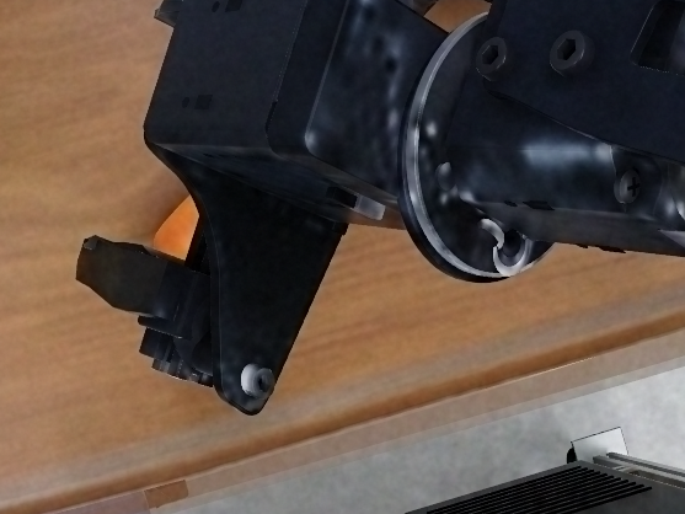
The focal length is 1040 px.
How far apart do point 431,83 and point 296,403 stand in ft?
0.643

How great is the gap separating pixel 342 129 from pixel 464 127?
0.056 ft

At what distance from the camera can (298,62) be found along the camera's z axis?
14.5 centimetres

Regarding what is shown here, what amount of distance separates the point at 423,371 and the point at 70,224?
0.401 ft

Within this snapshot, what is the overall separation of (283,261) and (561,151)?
0.070 metres

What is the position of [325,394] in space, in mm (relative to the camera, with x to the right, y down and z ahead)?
(-6, 44, 332)

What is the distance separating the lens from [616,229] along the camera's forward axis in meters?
0.141

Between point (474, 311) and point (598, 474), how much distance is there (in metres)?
0.515

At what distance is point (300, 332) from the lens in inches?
13.07

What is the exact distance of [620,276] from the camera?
13.83 inches

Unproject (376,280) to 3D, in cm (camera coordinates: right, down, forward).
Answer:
(1.1, 0.8, 33.7)

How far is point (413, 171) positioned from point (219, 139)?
2.9cm

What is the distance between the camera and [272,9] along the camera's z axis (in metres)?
0.153

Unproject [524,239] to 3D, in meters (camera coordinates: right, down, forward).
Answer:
(0.028, -0.003, 0.165)

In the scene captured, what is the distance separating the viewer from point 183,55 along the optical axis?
16.8 centimetres

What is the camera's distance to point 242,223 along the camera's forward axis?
18.5 cm

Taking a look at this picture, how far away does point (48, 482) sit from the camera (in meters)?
0.314

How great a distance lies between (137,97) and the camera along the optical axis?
1.080ft
